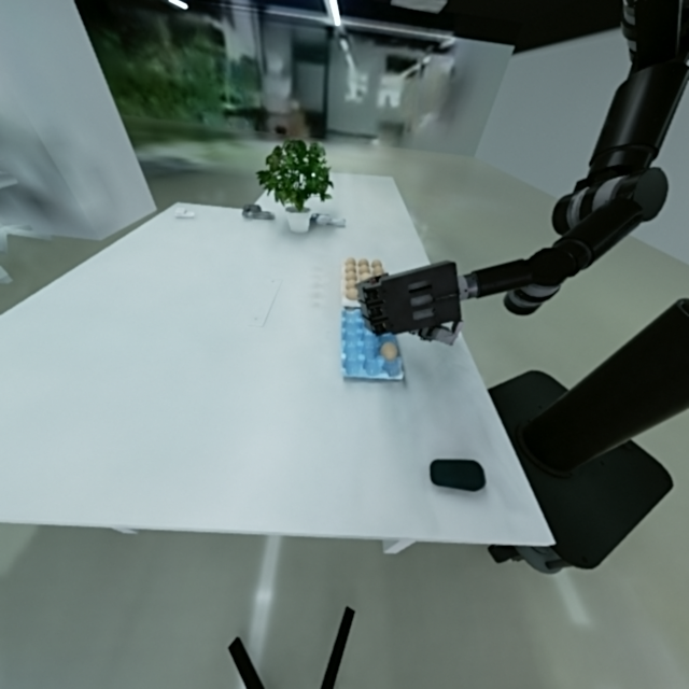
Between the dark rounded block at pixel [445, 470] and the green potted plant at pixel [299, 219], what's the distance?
I get 1114 mm.
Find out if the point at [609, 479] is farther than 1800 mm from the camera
No.
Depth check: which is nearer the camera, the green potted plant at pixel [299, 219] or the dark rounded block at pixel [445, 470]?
Should be the dark rounded block.
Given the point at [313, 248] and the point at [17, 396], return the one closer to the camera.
The nearer one is the point at [17, 396].
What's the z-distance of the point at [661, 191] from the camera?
It's about 500 mm away.
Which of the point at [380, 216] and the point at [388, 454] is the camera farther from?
The farther one is the point at [380, 216].
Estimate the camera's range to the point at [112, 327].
Depth: 654 mm.
